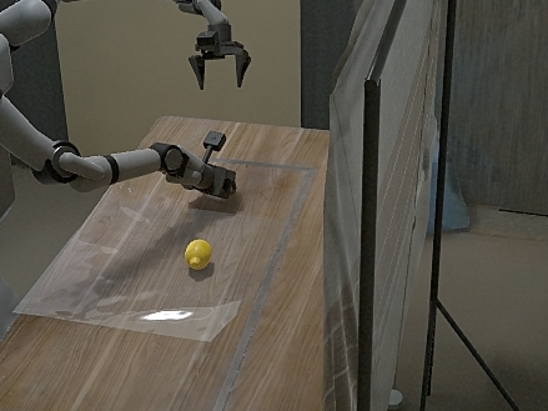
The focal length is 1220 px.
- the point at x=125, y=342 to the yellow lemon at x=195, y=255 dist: 1 foot.
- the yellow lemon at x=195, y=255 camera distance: 9 feet.
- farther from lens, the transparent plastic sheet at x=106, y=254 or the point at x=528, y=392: The point at x=528, y=392.
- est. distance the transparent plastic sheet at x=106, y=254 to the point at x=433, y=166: 6 feet.
